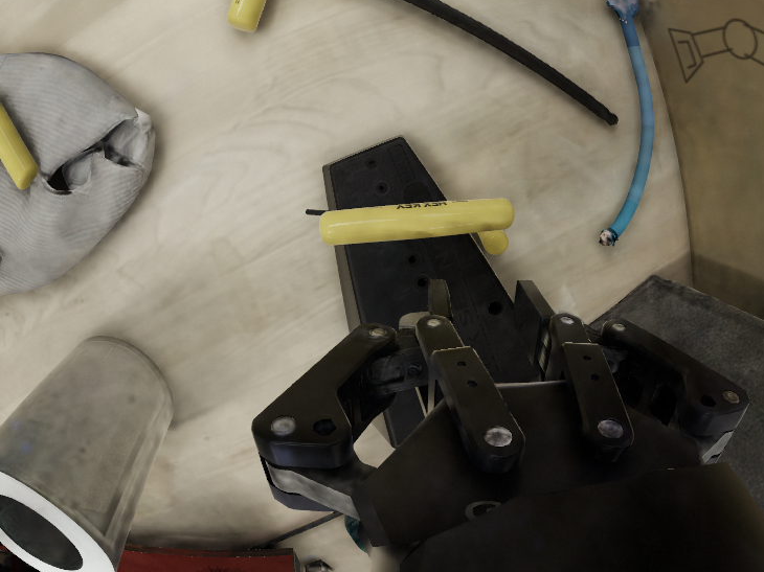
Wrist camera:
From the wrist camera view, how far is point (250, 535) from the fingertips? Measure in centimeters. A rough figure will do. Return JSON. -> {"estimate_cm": 35}
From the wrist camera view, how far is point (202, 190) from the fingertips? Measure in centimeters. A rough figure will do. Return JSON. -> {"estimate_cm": 18}
